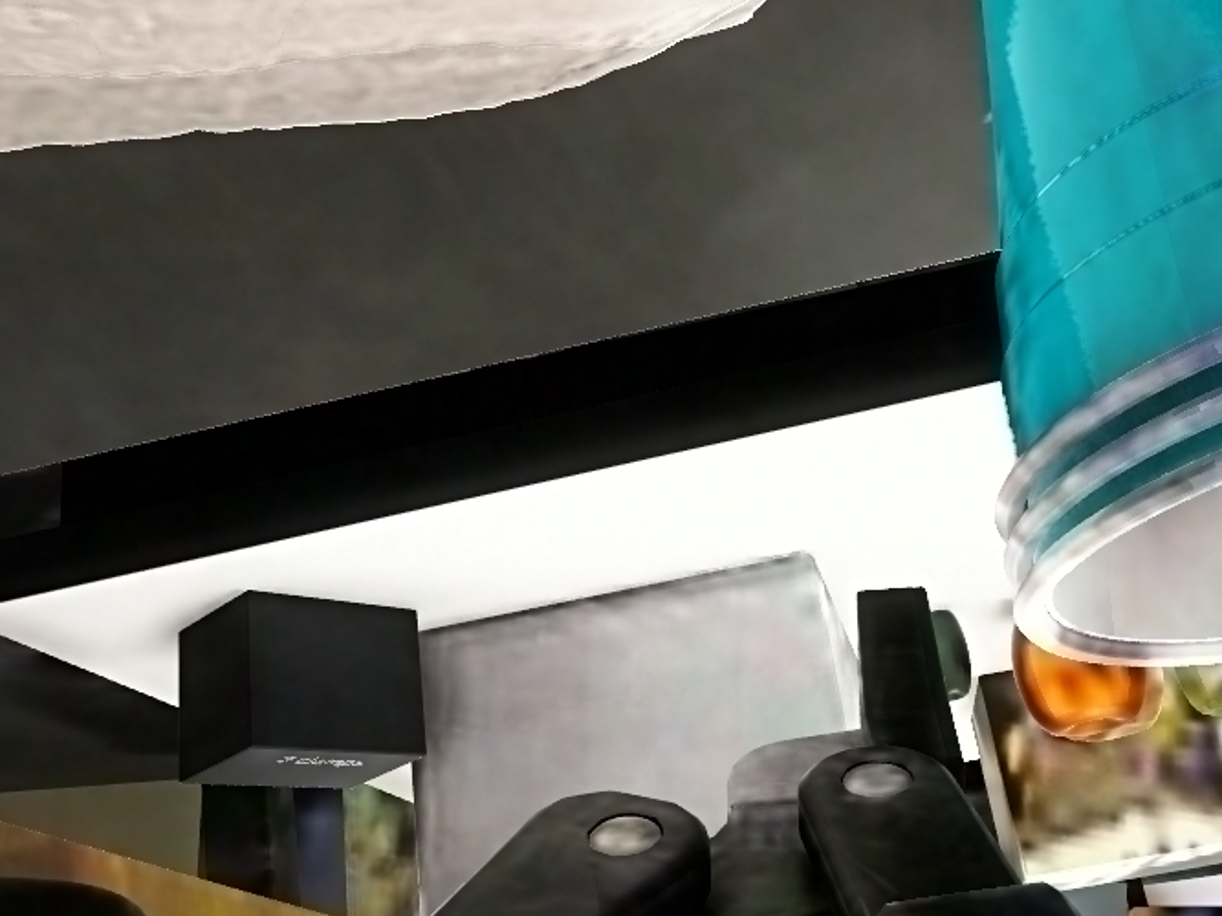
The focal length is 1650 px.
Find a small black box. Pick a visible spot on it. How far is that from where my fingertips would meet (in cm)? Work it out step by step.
Where the fingertips would meet: at (1098, 669), depth ~ 16.8 cm
Small black box: at (319, 686), depth ~ 75.3 cm
Forward = object depth - fingertip depth = 75.3 - 16.8 = 58.5 cm
Right of the fingertips ~ -23.4 cm
Down from the fingertips ~ 14.9 cm
Straight-line distance = sqrt(forward**2 + right**2 + down**2) = sqrt(58.5**2 + (-23.4)**2 + 14.9**2) = 64.7 cm
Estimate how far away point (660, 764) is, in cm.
79.1
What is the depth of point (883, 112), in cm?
32.3
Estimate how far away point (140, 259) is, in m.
0.327
